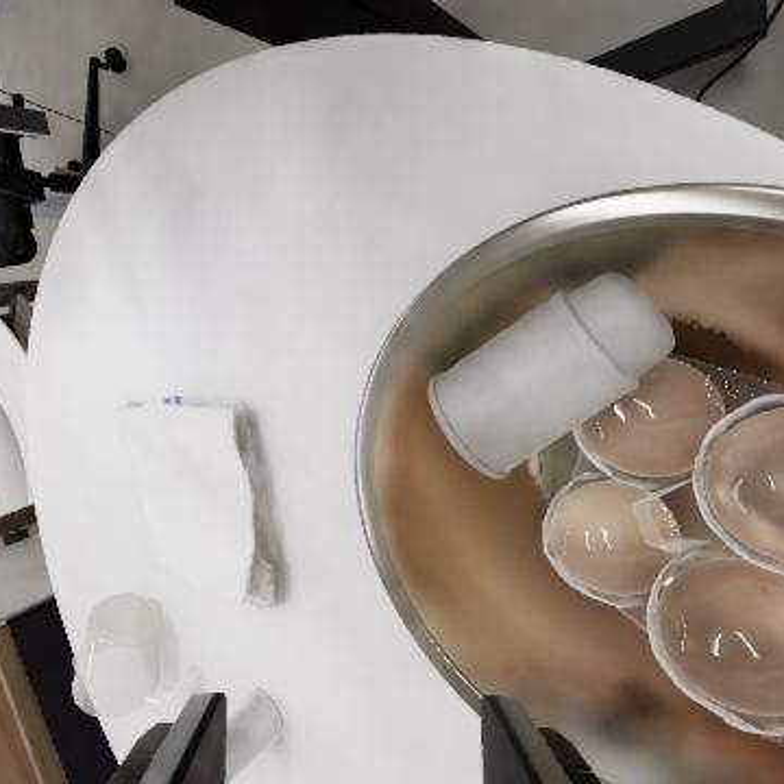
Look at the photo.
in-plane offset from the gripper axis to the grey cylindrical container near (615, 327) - Right by 75 mm / up by 92 mm.
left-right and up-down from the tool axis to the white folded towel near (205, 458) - Left by 96 mm / up by 45 mm.
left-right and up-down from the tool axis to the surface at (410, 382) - Right by 24 mm / up by 82 mm.
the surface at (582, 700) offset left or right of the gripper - Right by 88 mm.
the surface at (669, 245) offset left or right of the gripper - Right by 86 mm.
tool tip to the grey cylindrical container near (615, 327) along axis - 32 mm.
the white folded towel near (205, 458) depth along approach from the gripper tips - 251 mm.
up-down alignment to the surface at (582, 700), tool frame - Down by 36 mm.
